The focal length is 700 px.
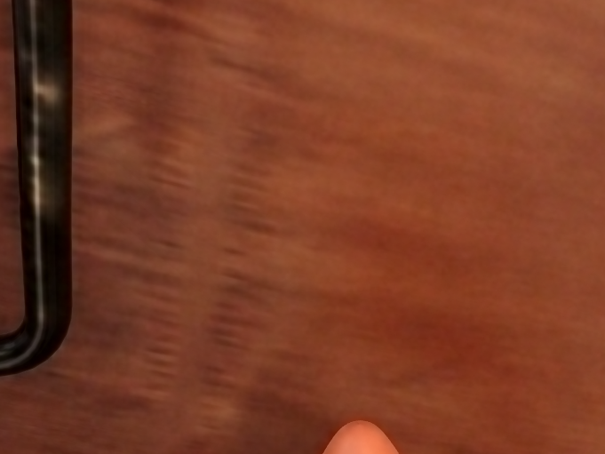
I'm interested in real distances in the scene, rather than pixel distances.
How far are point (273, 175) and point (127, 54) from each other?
3.8 centimetres

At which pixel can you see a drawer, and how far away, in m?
(43, 96), 0.113 m

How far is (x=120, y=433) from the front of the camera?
0.641ft

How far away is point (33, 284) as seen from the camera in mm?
128

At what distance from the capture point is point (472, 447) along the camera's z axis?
0.19 metres

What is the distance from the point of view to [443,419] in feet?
0.61

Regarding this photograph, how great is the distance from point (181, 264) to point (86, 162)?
0.102 feet

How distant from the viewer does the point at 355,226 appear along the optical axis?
0.16m

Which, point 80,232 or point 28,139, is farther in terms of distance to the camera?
point 80,232

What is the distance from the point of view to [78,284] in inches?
6.89

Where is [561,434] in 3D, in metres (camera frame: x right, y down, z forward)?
(0.073, 0.058, 0.187)

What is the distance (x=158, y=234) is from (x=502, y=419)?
0.10 m

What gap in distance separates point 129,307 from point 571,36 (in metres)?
0.12

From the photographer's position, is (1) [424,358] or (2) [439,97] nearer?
(2) [439,97]

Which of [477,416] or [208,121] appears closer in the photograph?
[208,121]

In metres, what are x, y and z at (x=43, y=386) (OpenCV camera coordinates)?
(-0.069, 0.043, 0.190)

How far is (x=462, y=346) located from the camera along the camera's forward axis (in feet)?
0.58

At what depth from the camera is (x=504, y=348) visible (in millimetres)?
175
